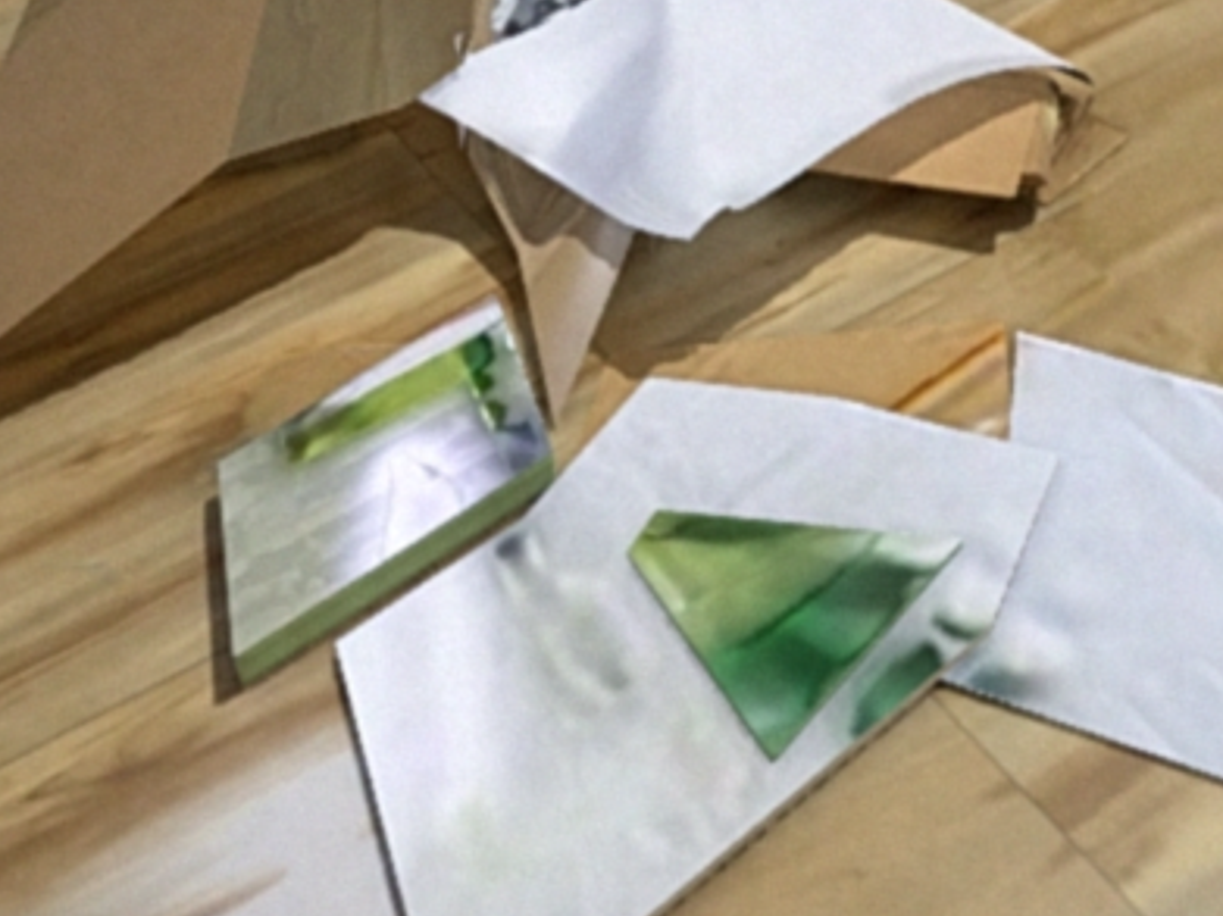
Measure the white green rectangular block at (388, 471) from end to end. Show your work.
Real size ~ 22.5 cm
Opposite edges: (225, 578), (528, 381)
Apparent size = sqrt((528 - 225)**2 + (578 - 381)**2) = 361 px
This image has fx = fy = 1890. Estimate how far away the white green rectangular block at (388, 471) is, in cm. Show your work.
Depth = focal length * real size / apparent size = 1890 * 22.5 / 361 = 117.8 cm
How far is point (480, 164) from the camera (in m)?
1.323
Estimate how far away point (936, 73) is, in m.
1.264
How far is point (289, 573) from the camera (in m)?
1.092
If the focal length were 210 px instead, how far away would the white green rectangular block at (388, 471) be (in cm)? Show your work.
Depth = focal length * real size / apparent size = 210 * 22.5 / 361 = 13.1 cm
